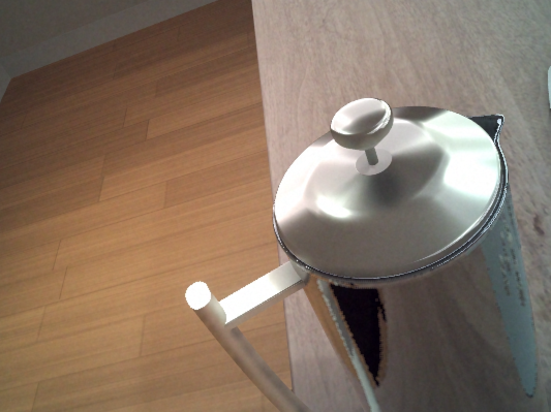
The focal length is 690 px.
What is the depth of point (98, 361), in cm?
161.7
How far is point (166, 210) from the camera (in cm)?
193.9
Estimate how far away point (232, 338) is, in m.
0.307
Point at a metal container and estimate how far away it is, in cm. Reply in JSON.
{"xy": [440, 325], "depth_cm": 28.1}
